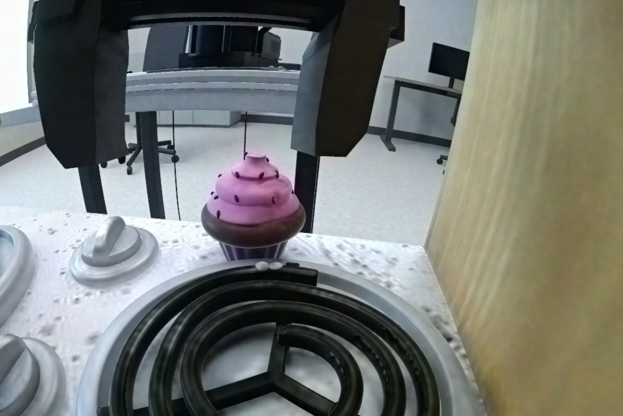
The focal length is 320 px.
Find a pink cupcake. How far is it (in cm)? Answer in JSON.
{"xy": [258, 200], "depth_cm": 13.2}
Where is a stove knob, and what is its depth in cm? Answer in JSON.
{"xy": [2, 378], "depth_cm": 6.0}
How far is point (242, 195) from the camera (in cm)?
13.1
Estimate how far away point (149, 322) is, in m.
0.093
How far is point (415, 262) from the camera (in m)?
0.182
